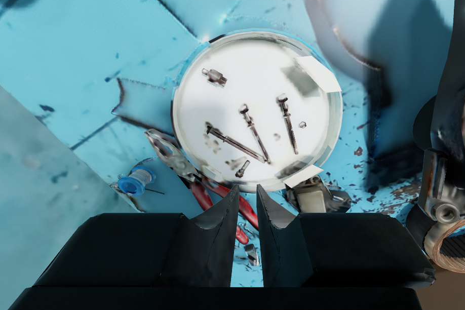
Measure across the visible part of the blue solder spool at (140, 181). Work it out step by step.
Actual size ~ 3.7 cm
Edge pixels: (139, 165), (141, 194)
Size in the image = sqrt((141 - 139)**2 + (194 - 165)**2) = 29 px
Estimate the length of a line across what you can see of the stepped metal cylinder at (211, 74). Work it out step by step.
Actual size ~ 2.5 cm
Edge pixels: (202, 69), (226, 83)
Size in the image = sqrt((226 - 202)**2 + (83 - 69)**2) = 28 px
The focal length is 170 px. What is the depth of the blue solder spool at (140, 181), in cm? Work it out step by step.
Depth = focal length * actual size / size in the image = 170 * 3.7 / 29 = 21.7 cm
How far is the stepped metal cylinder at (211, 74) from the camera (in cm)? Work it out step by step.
Depth = focal length * actual size / size in the image = 170 * 2.5 / 28 = 15.2 cm
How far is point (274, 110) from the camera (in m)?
0.175
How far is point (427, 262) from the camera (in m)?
0.027
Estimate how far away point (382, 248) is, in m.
0.028
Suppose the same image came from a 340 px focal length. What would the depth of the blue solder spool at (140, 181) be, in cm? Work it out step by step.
Depth = focal length * actual size / size in the image = 340 * 3.7 / 29 = 43.4 cm
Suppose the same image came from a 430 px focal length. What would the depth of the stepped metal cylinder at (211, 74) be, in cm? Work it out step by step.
Depth = focal length * actual size / size in the image = 430 * 2.5 / 28 = 38.4 cm
